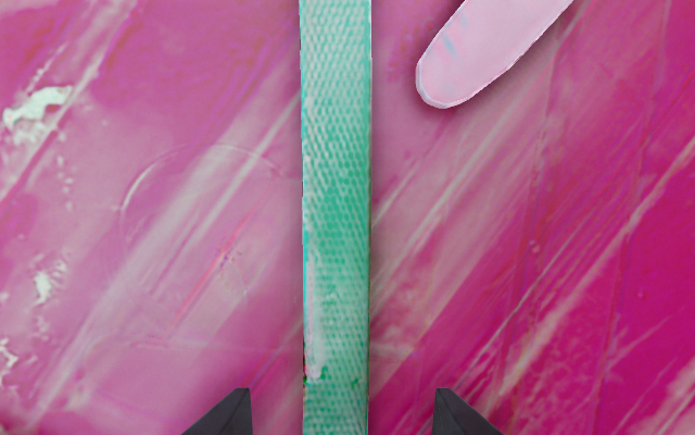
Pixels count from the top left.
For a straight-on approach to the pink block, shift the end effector three centimetres to the right and eight centimetres up.
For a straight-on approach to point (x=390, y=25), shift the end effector one centimetre to the right and eight centimetres up.
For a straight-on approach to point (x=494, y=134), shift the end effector three centimetres to the right and five centimetres up.
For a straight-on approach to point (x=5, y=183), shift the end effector eight centimetres to the left and four centimetres up.
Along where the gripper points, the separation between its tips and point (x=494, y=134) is three centimetres.
